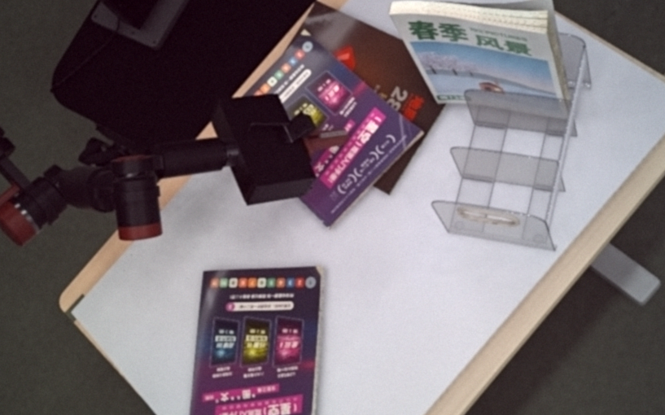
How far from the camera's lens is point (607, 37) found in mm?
2085

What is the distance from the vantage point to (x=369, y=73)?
144.2cm

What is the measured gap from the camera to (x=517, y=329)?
4.199 feet

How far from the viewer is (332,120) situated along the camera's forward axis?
1.430m

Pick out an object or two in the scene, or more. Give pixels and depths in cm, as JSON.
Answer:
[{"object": "purple magazine", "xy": [238, 325], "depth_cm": 138.0}, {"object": "thick book", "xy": [450, 50], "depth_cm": 122.3}]

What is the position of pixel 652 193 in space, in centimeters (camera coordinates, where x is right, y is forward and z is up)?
(62.3, 195.3, 2.8)

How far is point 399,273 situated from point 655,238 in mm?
791

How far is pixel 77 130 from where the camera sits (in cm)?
244.9

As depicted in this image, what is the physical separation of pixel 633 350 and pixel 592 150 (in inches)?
27.37

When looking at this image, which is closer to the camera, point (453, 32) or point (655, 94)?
point (453, 32)

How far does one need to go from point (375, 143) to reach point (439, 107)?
101 mm

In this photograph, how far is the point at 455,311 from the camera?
1.298 meters

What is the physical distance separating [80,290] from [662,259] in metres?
1.086

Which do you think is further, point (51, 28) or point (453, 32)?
point (51, 28)

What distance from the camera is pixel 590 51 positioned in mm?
1352

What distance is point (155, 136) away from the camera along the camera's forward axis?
6.540ft

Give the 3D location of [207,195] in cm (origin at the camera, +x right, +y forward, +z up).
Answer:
(-18.6, 147.2, 1.7)

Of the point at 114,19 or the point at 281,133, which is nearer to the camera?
the point at 281,133
